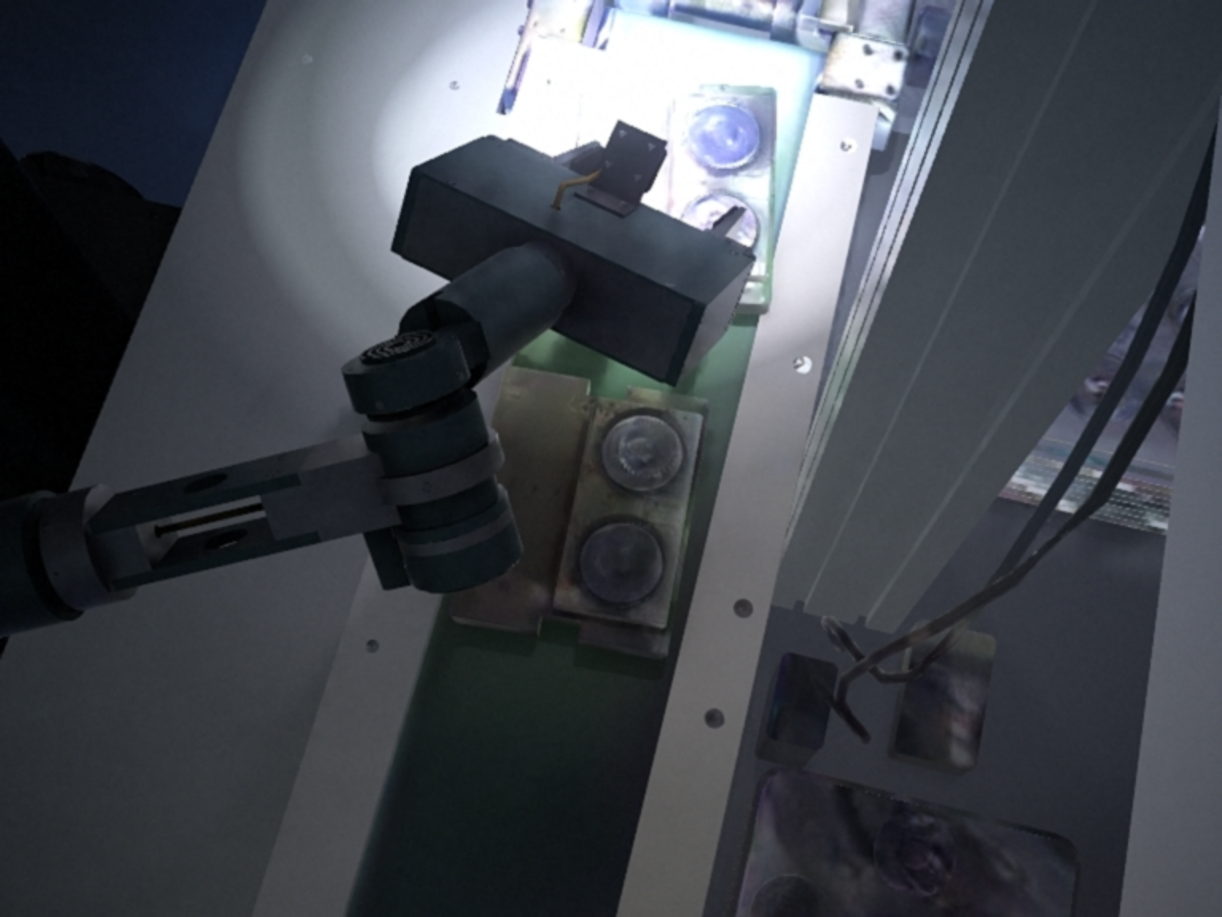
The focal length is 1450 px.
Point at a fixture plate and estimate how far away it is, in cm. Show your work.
Pixel: (548, 487)
Edge pixels: (559, 622), (600, 396)
Size in pixels = √((600 − 559)² + (622 − 396)²) = 230 px
Physical size ≈ 13.2 cm
Distance = focal length × physical size ÷ size in pixels = 1450 × 13.2 ÷ 230 = 83.2 cm
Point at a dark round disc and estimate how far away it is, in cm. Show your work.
Pixel: (630, 570)
Edge pixels: (581, 561), (661, 561)
Size in pixels = 661 − 581 = 80 px
Physical size ≈ 4.4 cm
Distance = focal length × physical size ÷ size in pixels = 1450 × 4.4 ÷ 80 = 79.8 cm
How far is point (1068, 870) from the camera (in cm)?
77.9
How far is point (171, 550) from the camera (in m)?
0.576
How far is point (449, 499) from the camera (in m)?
0.543
